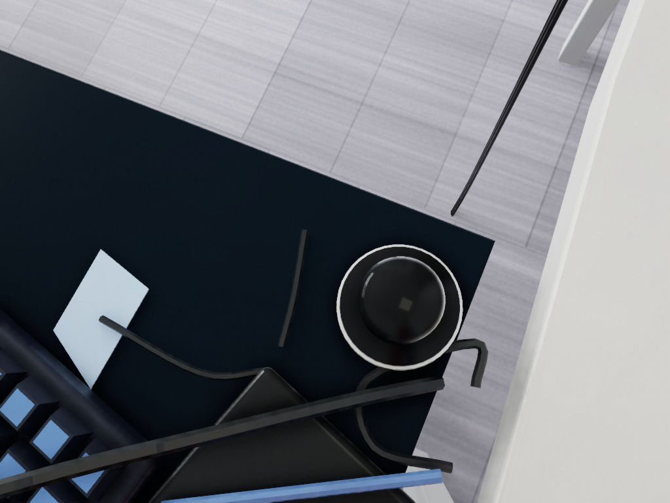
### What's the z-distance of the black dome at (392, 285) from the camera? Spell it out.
eighteen centimetres

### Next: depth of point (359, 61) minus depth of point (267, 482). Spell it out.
eighty-five centimetres

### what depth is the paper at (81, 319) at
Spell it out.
twenty-two centimetres

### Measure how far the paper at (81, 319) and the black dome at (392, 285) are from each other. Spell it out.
fourteen centimetres

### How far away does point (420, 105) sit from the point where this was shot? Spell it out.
one hundred one centimetres

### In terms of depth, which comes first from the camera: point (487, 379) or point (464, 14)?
point (487, 379)

